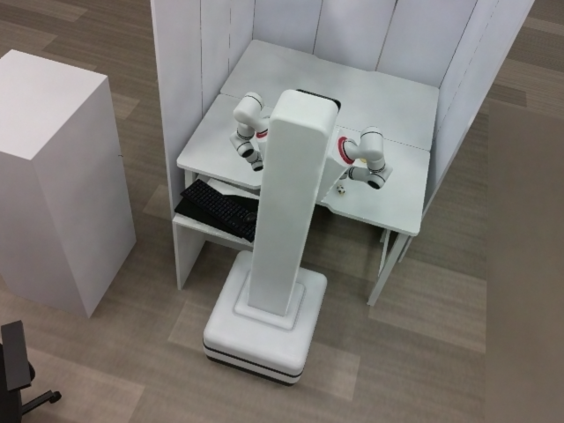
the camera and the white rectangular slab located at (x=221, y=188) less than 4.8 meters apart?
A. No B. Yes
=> B. Yes
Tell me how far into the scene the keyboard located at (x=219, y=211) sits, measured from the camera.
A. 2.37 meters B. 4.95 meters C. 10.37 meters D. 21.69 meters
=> A. 2.37 meters
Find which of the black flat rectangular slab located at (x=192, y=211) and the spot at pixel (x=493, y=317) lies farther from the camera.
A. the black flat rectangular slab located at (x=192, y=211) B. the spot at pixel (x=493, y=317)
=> B. the spot at pixel (x=493, y=317)
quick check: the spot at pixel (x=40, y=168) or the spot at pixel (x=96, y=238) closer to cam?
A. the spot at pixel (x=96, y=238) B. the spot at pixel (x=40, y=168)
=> B. the spot at pixel (x=40, y=168)
